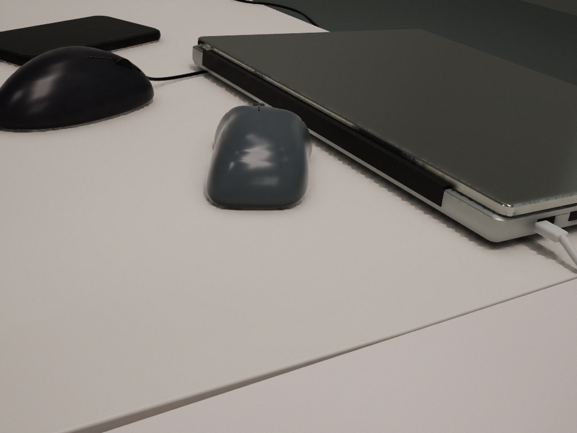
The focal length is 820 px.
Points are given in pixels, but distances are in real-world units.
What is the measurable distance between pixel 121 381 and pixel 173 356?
23mm

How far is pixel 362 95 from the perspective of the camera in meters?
0.527

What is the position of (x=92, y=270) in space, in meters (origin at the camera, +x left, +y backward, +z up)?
(0.080, -0.335, -0.022)

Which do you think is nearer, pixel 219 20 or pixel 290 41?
pixel 290 41

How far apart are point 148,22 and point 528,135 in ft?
1.314

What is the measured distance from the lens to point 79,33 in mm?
655

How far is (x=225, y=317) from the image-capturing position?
31.4 cm

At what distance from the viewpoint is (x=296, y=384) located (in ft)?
0.920

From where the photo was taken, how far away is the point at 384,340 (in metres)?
0.315

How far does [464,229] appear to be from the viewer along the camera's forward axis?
1.353 feet

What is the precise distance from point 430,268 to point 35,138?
23.4cm

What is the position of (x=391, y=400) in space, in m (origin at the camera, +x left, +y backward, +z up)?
(-0.035, -0.279, -0.062)

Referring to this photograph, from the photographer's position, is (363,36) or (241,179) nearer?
(241,179)

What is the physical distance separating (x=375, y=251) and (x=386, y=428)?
126 mm

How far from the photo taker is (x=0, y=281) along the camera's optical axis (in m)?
0.321

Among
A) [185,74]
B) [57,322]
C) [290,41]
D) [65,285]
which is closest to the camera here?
[57,322]

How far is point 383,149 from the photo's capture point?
45.1 cm
